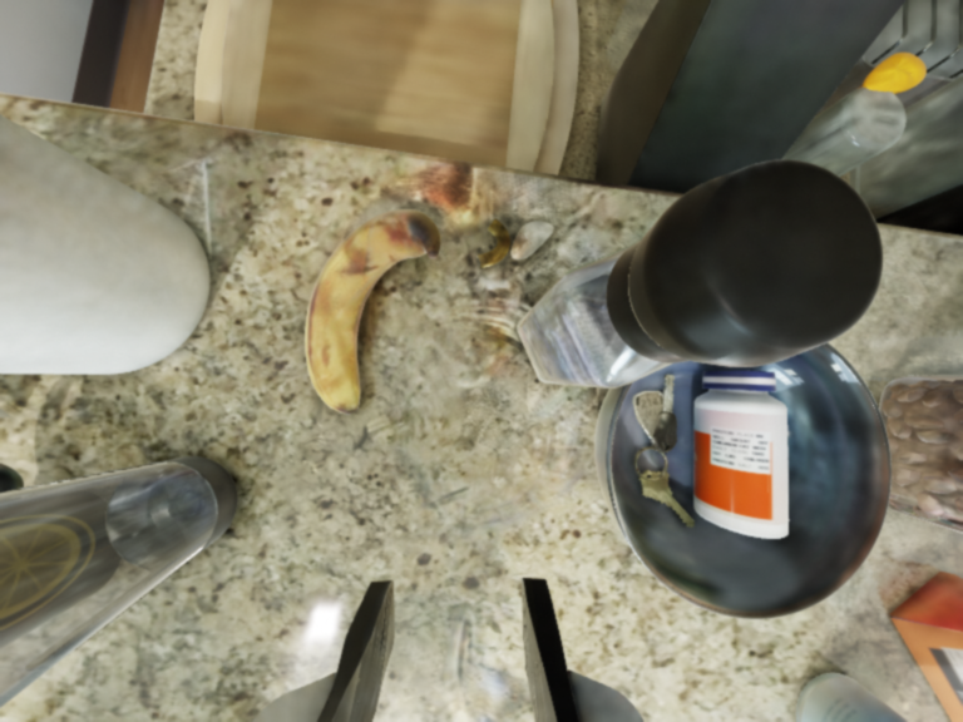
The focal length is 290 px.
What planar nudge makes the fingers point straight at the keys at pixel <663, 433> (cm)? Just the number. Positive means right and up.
[+14.8, +1.1]
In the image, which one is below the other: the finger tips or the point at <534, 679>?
the point at <534, 679>
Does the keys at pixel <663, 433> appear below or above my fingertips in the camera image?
above
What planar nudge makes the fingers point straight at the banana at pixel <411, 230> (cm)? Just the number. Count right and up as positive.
[-4.1, +15.9]
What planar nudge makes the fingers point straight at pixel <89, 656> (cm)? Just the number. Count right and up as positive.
[-27.8, -14.6]
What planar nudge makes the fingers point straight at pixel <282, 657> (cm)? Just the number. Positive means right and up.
[-14.3, -15.4]
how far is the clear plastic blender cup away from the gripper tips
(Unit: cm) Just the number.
17.1
